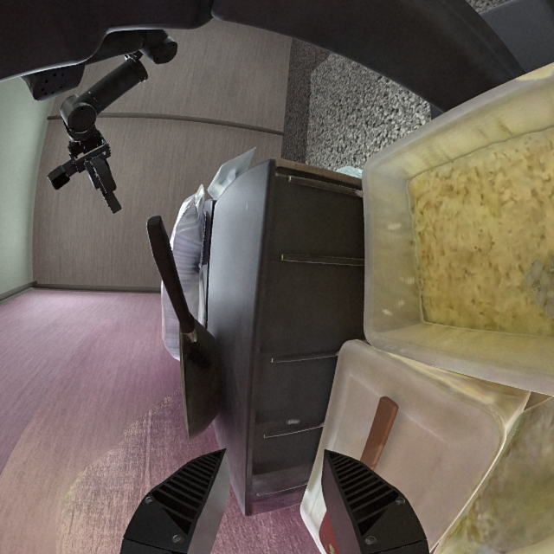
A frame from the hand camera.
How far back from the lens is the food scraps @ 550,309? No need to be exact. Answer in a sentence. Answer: The z-distance from the camera to the food scraps @ 550,309 is 12 centimeters.
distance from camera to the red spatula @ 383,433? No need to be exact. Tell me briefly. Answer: The red spatula @ 383,433 is at a depth of 18 centimeters.
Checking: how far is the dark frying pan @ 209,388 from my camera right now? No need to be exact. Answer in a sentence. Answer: The camera's distance to the dark frying pan @ 209,388 comes out to 37 centimeters.
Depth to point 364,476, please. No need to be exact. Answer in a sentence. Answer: As far as I can tell, point 364,476 is 9 centimeters from the camera.
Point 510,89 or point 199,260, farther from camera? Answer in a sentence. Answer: When point 510,89 and point 199,260 are compared by camera distance, the farther is point 199,260.
